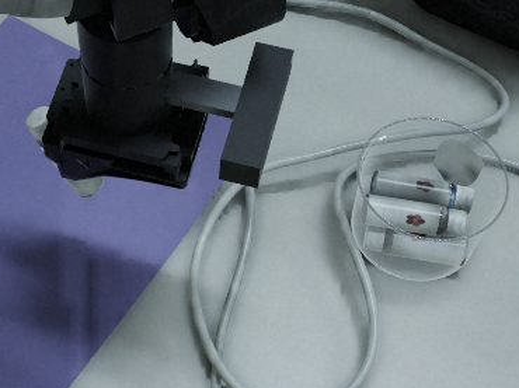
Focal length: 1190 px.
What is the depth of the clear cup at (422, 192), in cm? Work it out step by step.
Physical size ≈ 12.8 cm
Edge pixels: (371, 263), (469, 129)
Size in the image = sqrt((469 - 371)^2 + (263 - 129)^2) = 166 px
Distance from the camera = focal length * physical size / size in the image = 1190 * 12.8 / 166 = 91.8 cm
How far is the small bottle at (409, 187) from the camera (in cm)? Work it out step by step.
Physical size ≈ 7.8 cm
Edge pixels: (371, 180), (472, 200)
Size in the image = sqrt((472 - 371)^2 + (200 - 180)^2) = 103 px
Distance from the camera = focal length * physical size / size in the image = 1190 * 7.8 / 103 = 90.1 cm
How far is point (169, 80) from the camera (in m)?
0.740
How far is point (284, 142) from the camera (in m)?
1.003
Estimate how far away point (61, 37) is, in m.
1.063
